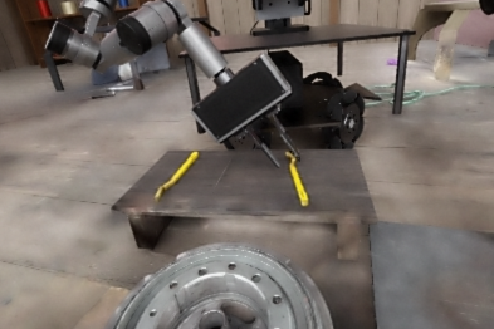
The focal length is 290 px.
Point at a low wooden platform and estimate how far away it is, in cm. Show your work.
Pixel: (351, 197)
Endpoints: (113, 204), (373, 204)
Size in the image = 373 - 113 = 260 px
Physical size ≈ 44.8 cm
Distance = focal length * physical size / size in the image = 290 * 44.8 / 260 = 50.0 cm
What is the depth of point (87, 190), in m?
0.77
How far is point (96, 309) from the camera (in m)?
0.34
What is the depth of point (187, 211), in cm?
49.3
